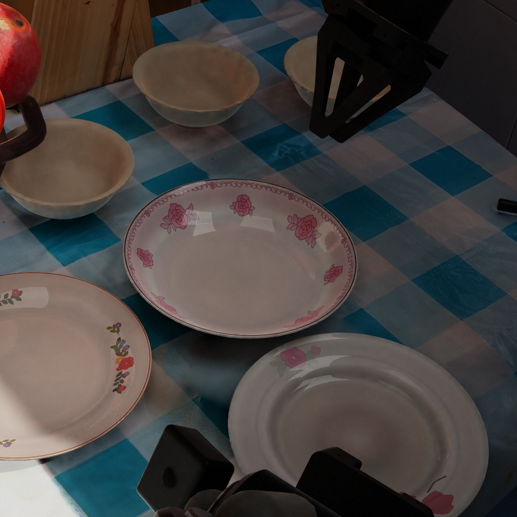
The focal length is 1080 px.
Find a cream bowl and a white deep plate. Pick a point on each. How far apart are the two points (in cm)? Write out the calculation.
Cream bowl: pixel (211, 89), depth ~ 102.0 cm
White deep plate: pixel (287, 243), depth ~ 87.3 cm
Offset across the image ~ 16.2 cm
Depth offset = 102.0 - 87.3 = 14.7 cm
Total distance = sqrt(offset across the image**2 + depth offset**2) = sqrt(16.2**2 + 14.7**2) = 21.9 cm
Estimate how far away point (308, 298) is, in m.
0.829
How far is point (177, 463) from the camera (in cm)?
54.8
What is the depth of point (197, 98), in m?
1.015
